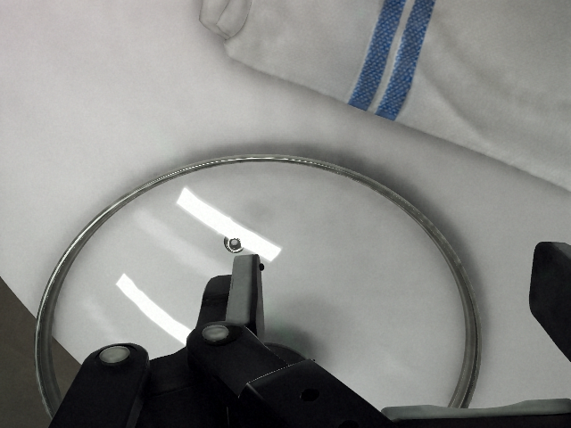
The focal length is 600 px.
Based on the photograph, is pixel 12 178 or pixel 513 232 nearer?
pixel 12 178

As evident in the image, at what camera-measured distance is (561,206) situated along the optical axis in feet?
1.05

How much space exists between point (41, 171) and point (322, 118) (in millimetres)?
142

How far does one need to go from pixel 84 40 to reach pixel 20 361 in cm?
101.5

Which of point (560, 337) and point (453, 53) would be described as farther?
point (453, 53)

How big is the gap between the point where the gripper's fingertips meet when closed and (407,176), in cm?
15.0

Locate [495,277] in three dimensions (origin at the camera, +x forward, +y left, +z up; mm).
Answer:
(335, -116, -35)

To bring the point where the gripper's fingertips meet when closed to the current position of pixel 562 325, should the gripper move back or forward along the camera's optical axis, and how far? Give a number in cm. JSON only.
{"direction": "back", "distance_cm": 2.5}

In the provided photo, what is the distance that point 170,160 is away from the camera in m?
0.30

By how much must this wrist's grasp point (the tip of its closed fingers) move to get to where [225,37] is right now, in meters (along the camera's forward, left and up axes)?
(0.109, 0.057, 0.096)

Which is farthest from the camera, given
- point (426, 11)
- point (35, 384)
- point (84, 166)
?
point (35, 384)

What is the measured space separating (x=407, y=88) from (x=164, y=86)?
0.12m

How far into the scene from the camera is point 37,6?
27.3cm

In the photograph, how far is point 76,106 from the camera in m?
0.29

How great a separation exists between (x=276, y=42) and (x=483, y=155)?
12.1cm

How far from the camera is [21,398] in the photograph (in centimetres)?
116.7

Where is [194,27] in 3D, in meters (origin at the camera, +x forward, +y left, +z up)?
(0.280, 0.042, 0.087)

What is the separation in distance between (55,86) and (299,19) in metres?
0.12

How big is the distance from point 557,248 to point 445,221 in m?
0.17

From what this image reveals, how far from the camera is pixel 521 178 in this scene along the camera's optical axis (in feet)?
1.03

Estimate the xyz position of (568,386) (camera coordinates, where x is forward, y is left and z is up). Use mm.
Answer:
(364, -171, -104)

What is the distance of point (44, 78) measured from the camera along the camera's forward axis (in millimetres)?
285

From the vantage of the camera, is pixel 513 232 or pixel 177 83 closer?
pixel 177 83

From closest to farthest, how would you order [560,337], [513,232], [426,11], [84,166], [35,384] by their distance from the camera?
[560,337]
[426,11]
[84,166]
[513,232]
[35,384]

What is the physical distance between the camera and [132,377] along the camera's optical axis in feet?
0.34

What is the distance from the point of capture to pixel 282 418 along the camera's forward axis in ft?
0.28

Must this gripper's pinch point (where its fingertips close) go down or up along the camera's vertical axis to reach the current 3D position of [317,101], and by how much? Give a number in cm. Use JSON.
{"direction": "up", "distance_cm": 7.0}
